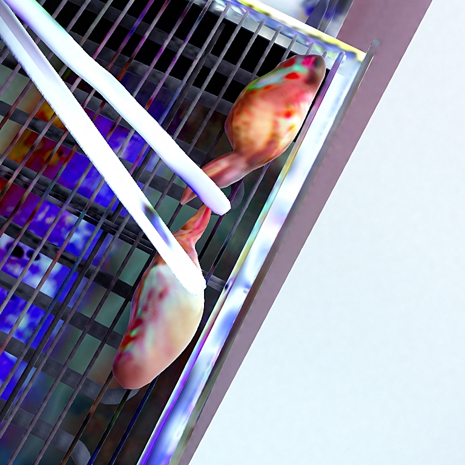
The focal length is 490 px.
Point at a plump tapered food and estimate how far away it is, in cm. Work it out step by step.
Position in the image: (275, 97)
Opposite edges: (226, 187), (301, 55)
Size in the image = √((301 − 226)² + (187 − 55)²) = 152 px
Actual size ≈ 12.6 cm
Depth = focal length × actual size / size in the image = 490 × 12.6 / 152 = 40.6 cm
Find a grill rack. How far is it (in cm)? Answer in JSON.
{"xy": [34, 182], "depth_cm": 40.3}
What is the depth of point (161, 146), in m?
0.290
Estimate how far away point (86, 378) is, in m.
0.392
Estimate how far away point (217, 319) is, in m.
0.395
